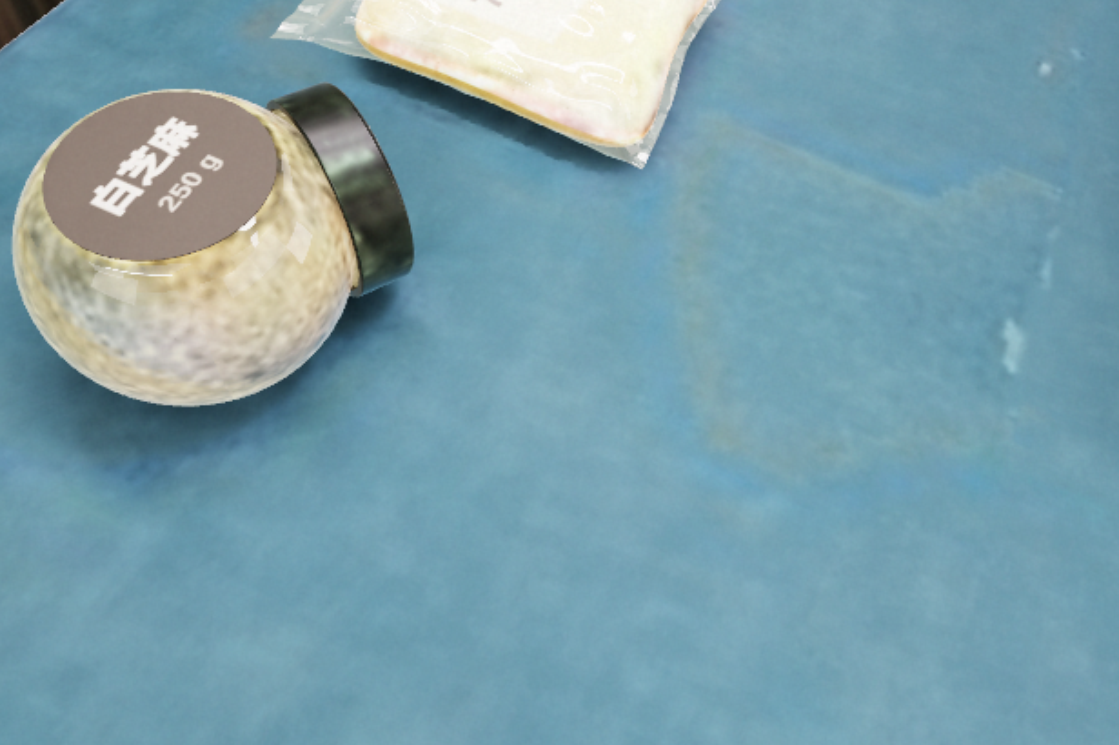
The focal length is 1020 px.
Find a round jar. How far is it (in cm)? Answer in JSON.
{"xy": [246, 277], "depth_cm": 27.6}
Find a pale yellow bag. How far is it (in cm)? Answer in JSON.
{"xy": [484, 33], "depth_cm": 39.1}
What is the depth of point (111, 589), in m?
0.290
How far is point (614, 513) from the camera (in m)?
0.320
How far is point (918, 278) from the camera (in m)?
0.387
